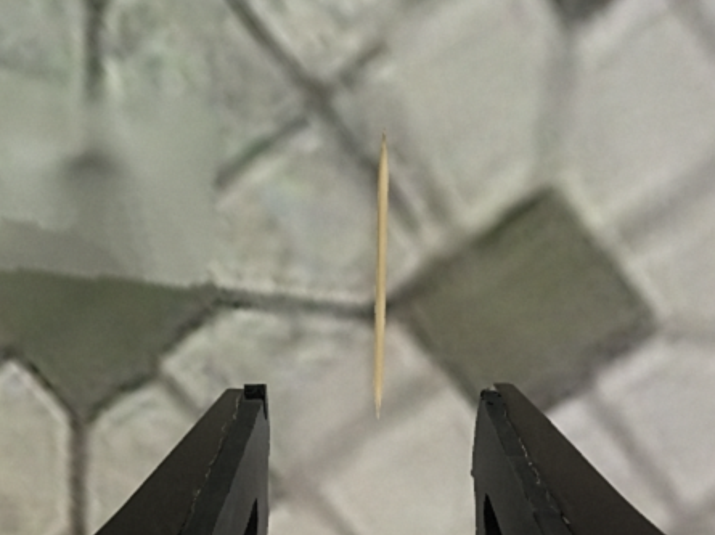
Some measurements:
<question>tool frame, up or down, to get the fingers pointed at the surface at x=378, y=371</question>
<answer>down</answer>
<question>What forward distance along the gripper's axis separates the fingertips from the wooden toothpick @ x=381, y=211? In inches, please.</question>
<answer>2.3</answer>
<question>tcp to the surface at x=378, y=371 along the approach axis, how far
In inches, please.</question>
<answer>1.9</answer>
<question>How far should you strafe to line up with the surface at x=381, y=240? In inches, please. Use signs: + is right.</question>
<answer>0.1</answer>
